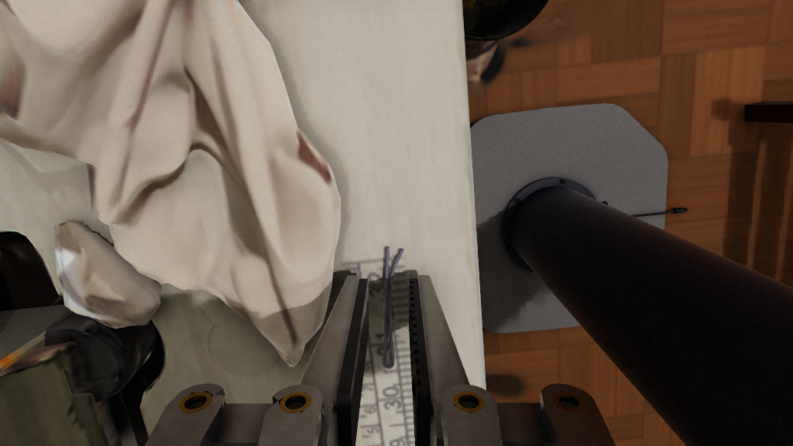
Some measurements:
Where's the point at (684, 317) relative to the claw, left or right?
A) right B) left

A) right

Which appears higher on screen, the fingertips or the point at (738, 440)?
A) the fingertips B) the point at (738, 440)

A) the fingertips

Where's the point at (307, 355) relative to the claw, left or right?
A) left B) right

A) left

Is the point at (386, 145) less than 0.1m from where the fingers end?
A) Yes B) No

A) Yes

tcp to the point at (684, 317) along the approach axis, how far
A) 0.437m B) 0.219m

B) 0.219m

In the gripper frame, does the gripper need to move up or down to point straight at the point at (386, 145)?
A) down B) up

B) up

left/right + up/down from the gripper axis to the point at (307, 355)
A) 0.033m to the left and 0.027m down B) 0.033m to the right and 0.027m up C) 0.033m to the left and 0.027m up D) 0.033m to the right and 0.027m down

A) 0.033m to the left and 0.027m down

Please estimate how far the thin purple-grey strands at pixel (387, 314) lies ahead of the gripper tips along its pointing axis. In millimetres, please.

9mm

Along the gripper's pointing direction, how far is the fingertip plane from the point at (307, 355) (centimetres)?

1.0cm

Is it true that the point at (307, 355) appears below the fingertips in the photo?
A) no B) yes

B) yes

